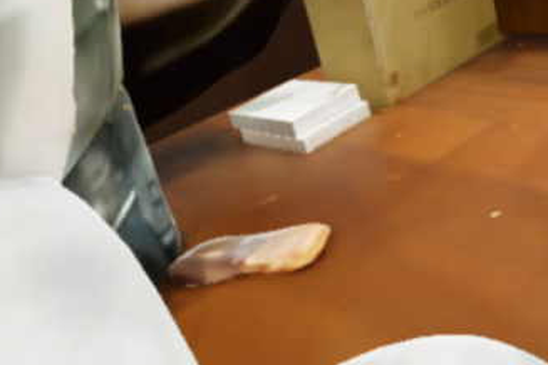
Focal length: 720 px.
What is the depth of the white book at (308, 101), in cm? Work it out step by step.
True size ≈ 14.4 cm
Opposite edges: (251, 130), (345, 83)
Size in pixels = √((345 − 251)² + (130 − 83)²) = 105 px
Distance from the camera = focal length × true size / size in pixels = 720 × 14.4 / 105 = 98.7 cm
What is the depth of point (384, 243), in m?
0.683
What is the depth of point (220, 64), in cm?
94.1
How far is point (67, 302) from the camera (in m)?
0.345
